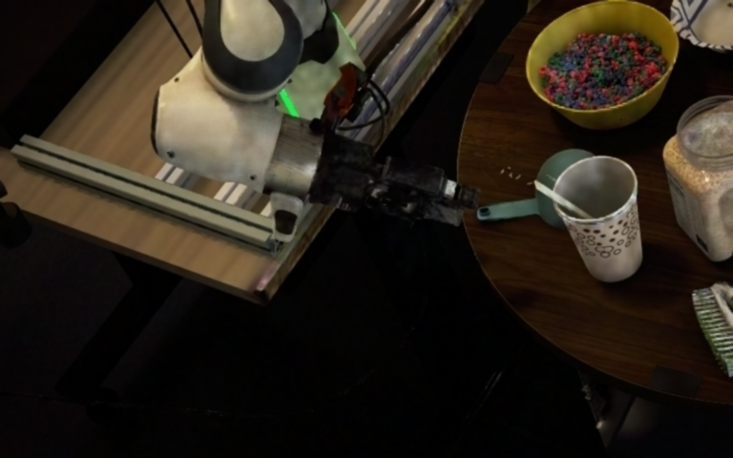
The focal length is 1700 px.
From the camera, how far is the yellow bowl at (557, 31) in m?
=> about 1.99 metres
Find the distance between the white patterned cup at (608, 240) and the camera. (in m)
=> about 1.74 metres
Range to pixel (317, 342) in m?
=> about 3.30 metres
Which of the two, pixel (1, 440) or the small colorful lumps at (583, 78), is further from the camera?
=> pixel (1, 440)
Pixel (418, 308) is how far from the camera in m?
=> about 2.67 metres
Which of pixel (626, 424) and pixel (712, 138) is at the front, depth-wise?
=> pixel (712, 138)
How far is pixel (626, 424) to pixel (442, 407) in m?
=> about 0.75 metres
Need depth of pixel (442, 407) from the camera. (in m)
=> about 2.92 metres
